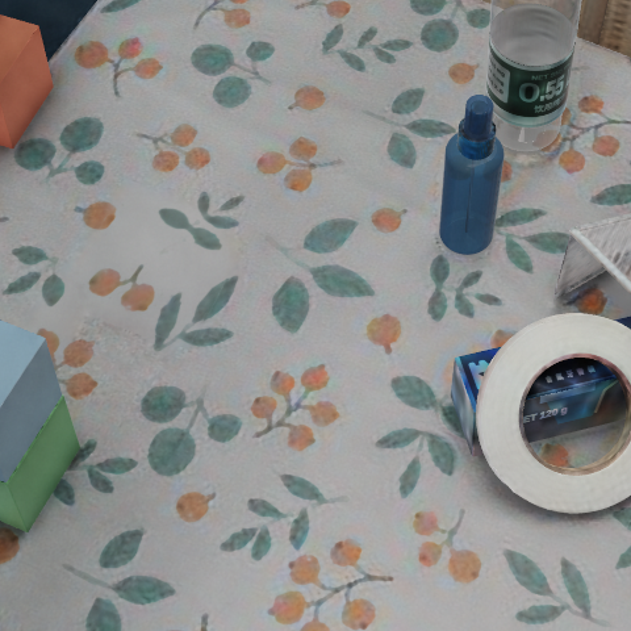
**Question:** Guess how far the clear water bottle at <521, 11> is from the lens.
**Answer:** Approximately 41.2 inches.

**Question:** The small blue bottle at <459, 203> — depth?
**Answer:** Approximately 42.9 inches.

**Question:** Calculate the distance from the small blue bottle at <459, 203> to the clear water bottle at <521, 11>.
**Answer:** Approximately 5.6 inches.

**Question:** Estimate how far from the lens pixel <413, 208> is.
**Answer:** Approximately 45.8 inches.

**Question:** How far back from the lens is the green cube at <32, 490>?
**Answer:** Approximately 39.4 inches.

